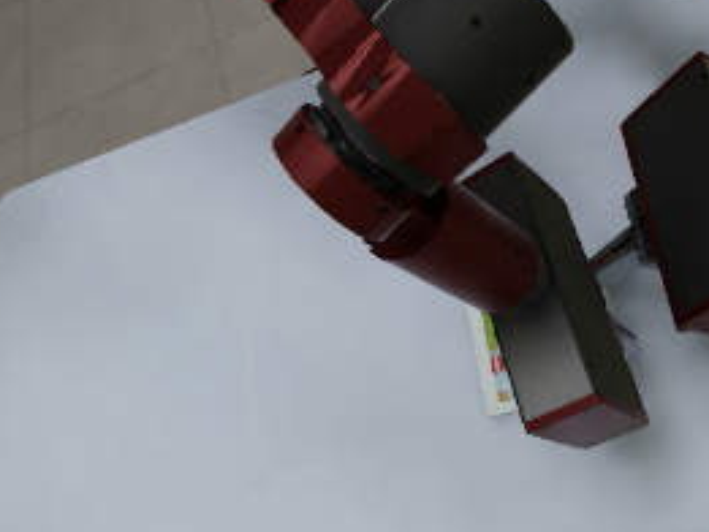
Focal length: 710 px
**How long would a straight line from point (237,44) to point (680,118) be in mm? Return JSON.**
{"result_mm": 1720}

**How long would a straight line from point (482,291) to point (31,164) be in mm? Return JSON.**
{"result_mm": 1997}

**How long would a straight line from point (468,6) to point (536,77) be in mm? Return JSON.**
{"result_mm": 35}

**What distance separates point (680,118) from the camera in mm? Return JSON.**
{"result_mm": 436}

**Please tell me the depth of point (482,291) as seen from the camera. [mm] Return JSON.**
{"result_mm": 332}

**Of point (539,42) and point (31,164), which lies nearer to the camera? Return JSON.**
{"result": "point (539,42)"}

